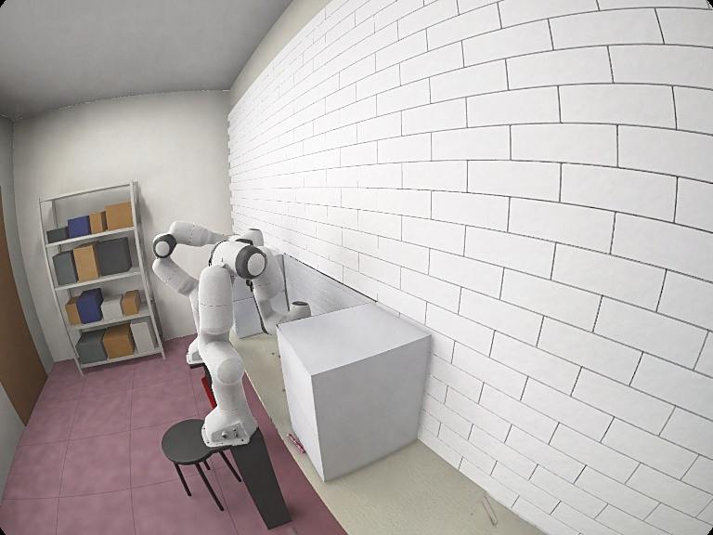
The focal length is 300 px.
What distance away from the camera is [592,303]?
446mm

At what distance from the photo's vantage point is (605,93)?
34.0cm

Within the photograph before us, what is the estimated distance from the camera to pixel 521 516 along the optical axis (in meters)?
0.58

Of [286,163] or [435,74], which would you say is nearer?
[435,74]

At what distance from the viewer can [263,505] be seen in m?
1.06

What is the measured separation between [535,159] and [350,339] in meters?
0.64

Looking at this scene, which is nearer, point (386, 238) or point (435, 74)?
point (435, 74)

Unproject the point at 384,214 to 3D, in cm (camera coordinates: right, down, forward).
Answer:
(8.8, -16.6, 93.3)

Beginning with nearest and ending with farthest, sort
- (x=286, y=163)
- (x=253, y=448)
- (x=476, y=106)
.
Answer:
(x=476, y=106)
(x=253, y=448)
(x=286, y=163)

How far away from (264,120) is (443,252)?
1.62 m

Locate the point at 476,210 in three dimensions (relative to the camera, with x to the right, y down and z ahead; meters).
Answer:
(0.274, -0.130, 0.649)

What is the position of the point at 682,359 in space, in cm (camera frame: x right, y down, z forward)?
(56.0, 15.9, 28.5)

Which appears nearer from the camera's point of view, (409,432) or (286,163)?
(409,432)

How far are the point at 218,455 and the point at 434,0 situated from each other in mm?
2455

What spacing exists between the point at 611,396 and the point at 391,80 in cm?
97.6

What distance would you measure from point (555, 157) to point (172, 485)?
90.13 inches

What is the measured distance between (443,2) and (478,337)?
87.5 cm

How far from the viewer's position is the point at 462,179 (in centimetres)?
66.4

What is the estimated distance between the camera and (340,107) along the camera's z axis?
1.03 m

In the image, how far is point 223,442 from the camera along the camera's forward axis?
0.90m

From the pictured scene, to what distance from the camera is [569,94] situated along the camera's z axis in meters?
0.40

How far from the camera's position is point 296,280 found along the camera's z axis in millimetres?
1671

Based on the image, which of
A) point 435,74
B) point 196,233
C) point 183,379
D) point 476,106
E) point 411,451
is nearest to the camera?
point 476,106
